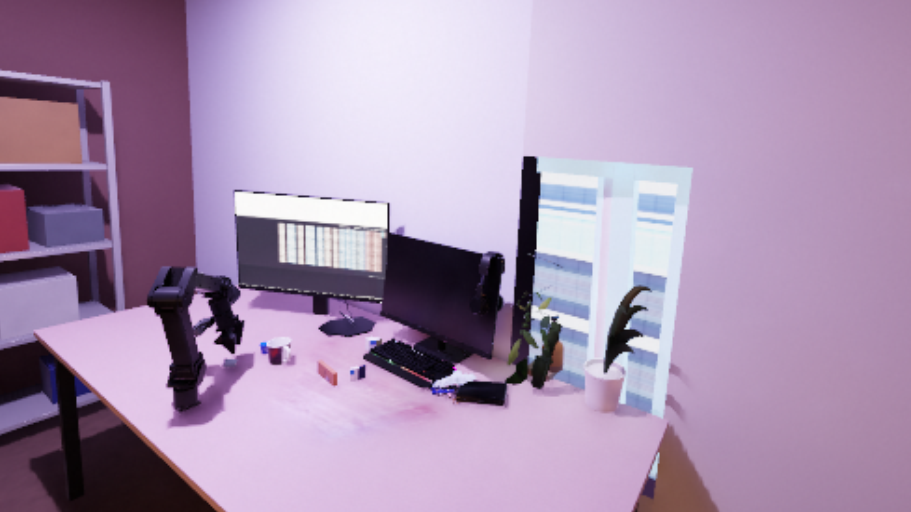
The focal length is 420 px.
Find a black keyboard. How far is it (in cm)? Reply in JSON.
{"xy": [421, 363], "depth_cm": 157.0}
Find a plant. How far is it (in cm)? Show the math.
Location: (600, 399)
Edges: (592, 409), (638, 285)
Size in pixels = sqrt((638 - 592)^2 + (409 - 285)^2) = 132 px
Real size ≈ 44.5 cm
Depth = focal length * real size / size in pixels = 420 * 44.5 / 132 = 141.6 cm
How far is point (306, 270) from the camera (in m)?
1.941
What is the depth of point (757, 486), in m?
1.261
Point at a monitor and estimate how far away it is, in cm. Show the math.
Location: (293, 259)
Edges: (236, 240), (387, 253)
Size in pixels = sqrt((387 - 236)^2 + (253 - 240)^2) = 152 px
Real size ≈ 72.2 cm
Depth = focal length * real size / size in pixels = 420 * 72.2 / 152 = 199.5 cm
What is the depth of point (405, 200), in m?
1.903
